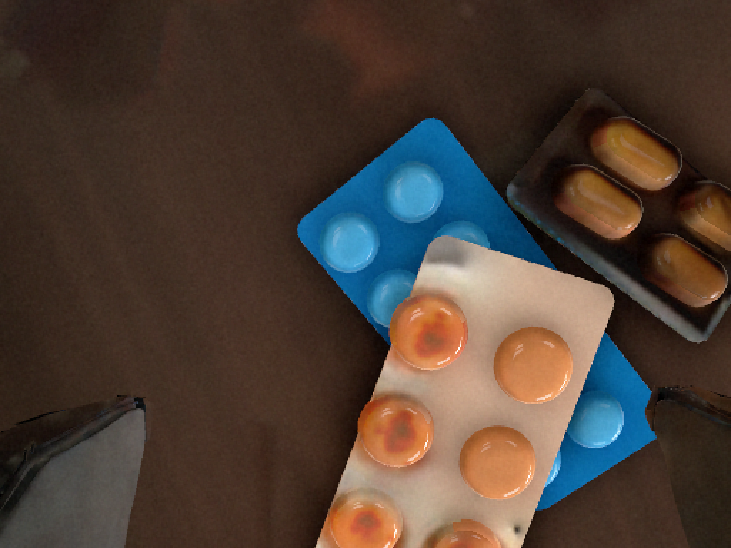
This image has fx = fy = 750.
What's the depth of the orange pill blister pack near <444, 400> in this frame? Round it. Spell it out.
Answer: seventeen centimetres
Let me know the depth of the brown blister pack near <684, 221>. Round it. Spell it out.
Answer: sixteen centimetres
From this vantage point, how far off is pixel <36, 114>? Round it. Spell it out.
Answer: seventeen centimetres
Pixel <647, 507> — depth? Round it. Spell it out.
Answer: eighteen centimetres
